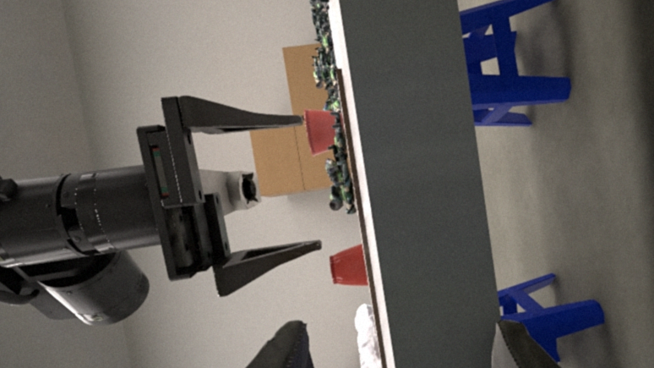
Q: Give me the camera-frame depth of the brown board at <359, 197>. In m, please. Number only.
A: 0.192
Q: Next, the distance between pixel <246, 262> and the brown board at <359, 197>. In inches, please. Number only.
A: 5.3
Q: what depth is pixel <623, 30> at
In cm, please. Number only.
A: 100.3
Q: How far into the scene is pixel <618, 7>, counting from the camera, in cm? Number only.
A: 101.3
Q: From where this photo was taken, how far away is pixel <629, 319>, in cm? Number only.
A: 106.7
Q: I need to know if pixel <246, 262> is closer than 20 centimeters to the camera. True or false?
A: False
